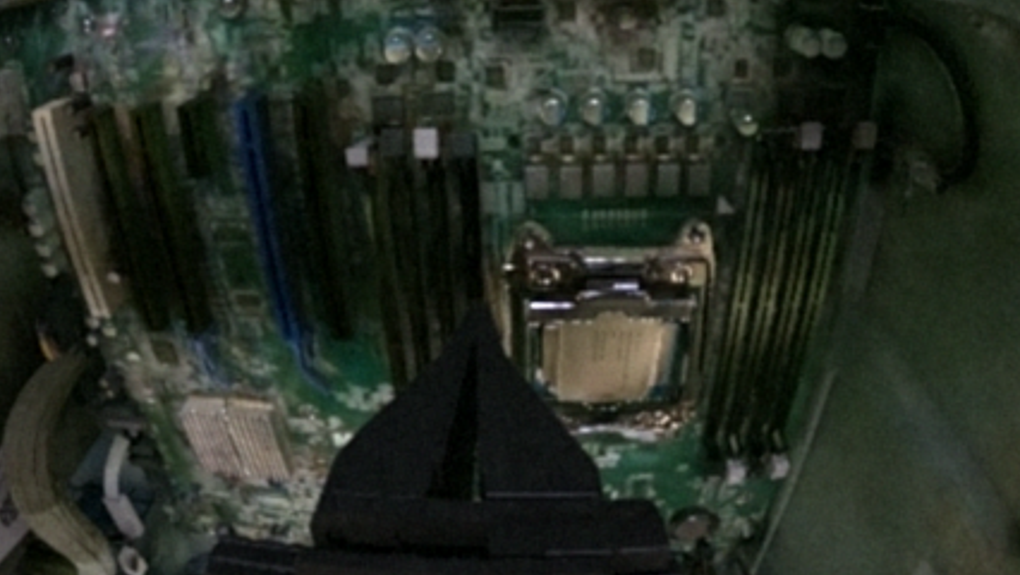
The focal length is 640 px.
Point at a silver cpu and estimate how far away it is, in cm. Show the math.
Location: (645, 370)
Edge pixels: (544, 356), (674, 356)
Span in pixels = 674 − 544 = 130 px
Physical span ≈ 4.9 cm
Distance = focal length × physical span ÷ span in pixels = 640 × 4.9 ÷ 130 = 24.1 cm
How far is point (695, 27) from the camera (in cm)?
18.2
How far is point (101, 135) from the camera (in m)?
0.185
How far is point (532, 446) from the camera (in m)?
0.114
